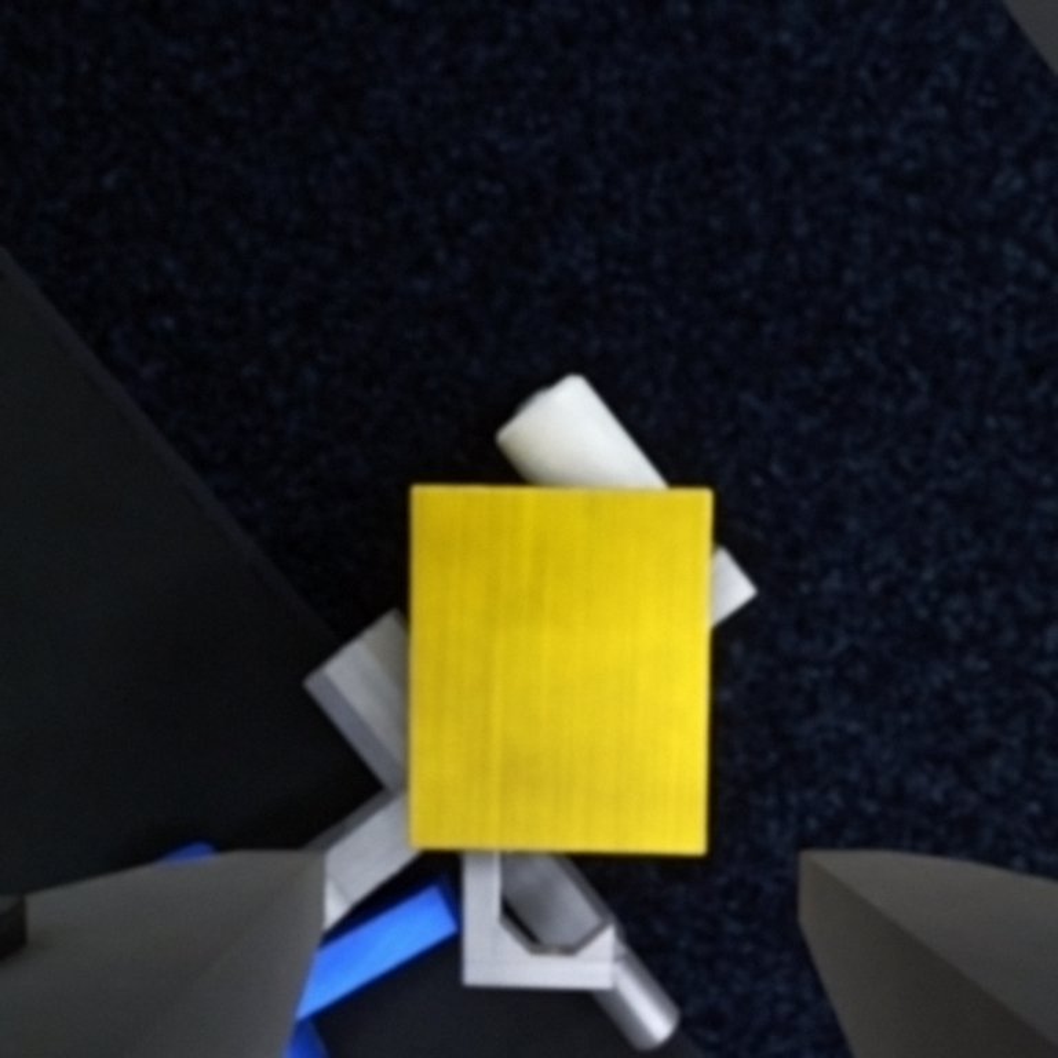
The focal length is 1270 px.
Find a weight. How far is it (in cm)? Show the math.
Position in the image: (542, 586)
Opposite edges: (556, 987), (560, 487)
Span in pixels = √((560 − 556)² + (987 − 487)²) = 500 px
True span ≈ 6.4 cm
Depth = focal length × true span / span in pixels = 1270 × 6.4 / 500 = 16.3 cm
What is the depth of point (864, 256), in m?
0.182
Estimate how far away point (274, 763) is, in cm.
19.4
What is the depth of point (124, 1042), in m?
0.067
